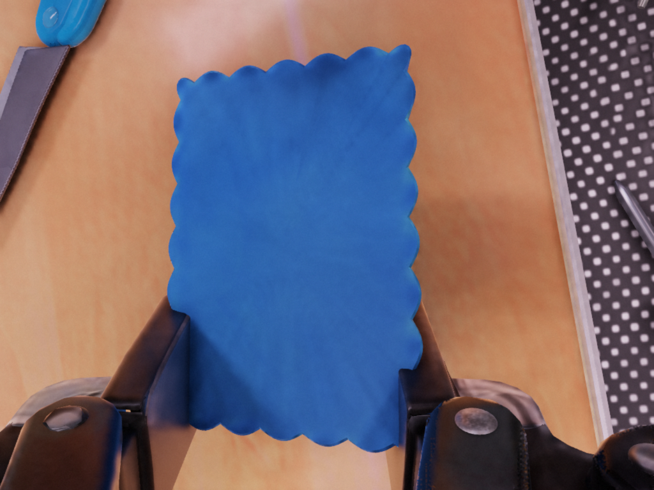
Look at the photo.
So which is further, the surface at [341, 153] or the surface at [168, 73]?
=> surface at [168, 73]
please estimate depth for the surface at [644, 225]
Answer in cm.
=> 24.7
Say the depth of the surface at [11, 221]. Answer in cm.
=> 22.2
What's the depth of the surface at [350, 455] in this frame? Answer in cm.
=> 17.3
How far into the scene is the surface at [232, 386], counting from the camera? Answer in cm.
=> 10.6
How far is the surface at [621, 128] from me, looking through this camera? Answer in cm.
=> 25.8
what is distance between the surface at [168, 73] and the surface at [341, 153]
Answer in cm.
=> 11.4
